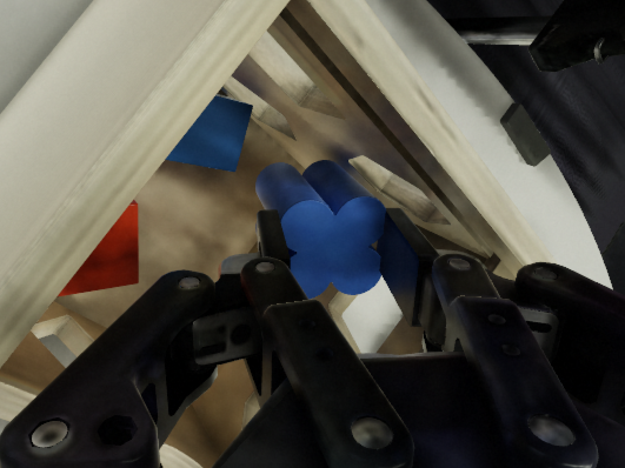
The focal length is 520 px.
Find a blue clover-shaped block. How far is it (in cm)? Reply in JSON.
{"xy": [343, 220], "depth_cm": 16.4}
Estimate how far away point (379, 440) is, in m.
0.071
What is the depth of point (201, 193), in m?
0.244
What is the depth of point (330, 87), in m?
0.131
